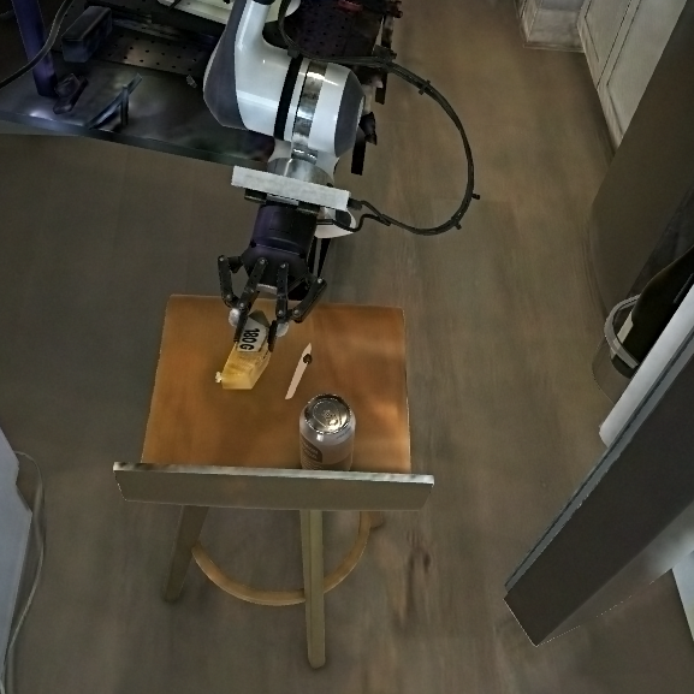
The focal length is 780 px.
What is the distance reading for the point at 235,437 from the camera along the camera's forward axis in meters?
1.01

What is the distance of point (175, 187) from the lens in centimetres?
212.0

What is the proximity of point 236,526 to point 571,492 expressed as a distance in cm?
71.8

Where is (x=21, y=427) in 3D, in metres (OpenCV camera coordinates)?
(-0.688, 0.170, 1.651)

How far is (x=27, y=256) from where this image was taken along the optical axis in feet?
6.33

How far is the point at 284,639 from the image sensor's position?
4.729 ft

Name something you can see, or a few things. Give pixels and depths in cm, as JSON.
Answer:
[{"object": "grey can", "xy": [321, 428], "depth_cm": 89.9}, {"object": "yellow cheese package", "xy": [243, 357], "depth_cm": 91.4}]

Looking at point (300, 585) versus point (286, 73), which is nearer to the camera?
point (286, 73)

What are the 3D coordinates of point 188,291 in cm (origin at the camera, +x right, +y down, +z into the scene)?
(-38.6, -13.4, 191.1)

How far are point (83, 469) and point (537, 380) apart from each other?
1035 millimetres

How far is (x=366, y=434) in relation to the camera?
1.03 metres

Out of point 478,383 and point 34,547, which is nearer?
point 34,547

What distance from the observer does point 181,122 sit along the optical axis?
45.71 inches

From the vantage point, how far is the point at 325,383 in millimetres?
1078

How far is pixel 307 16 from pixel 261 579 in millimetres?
1020

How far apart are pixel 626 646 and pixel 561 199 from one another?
1244 mm

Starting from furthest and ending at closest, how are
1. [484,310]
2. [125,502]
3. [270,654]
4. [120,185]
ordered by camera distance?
[120,185] → [484,310] → [125,502] → [270,654]

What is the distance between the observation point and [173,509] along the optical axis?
1574mm
